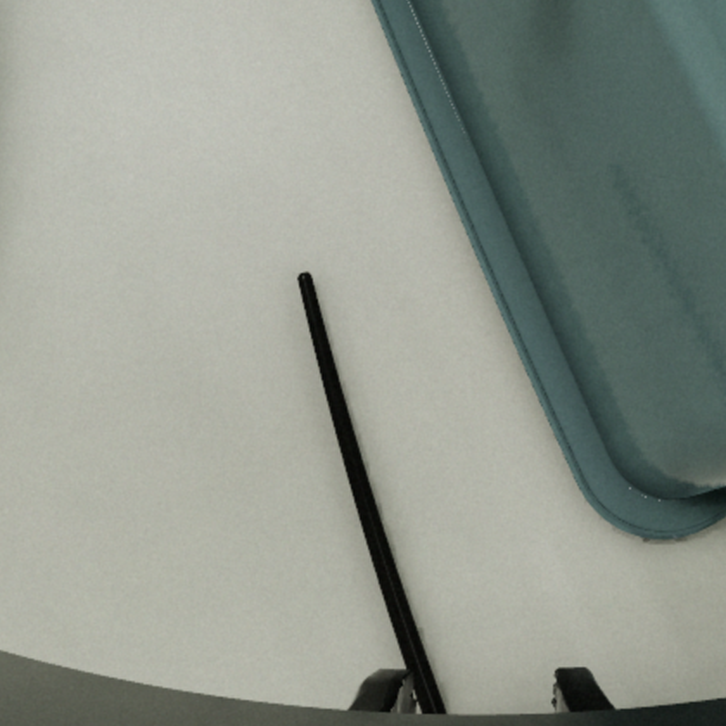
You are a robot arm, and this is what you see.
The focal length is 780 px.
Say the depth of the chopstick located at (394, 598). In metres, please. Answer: 0.211 metres
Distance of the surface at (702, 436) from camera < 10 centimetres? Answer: no
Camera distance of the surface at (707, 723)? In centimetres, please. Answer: 1.5 centimetres
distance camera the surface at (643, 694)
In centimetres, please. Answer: 21.9 centimetres
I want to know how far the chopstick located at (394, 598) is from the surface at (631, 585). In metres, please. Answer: 0.070 metres
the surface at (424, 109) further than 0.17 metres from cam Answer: yes
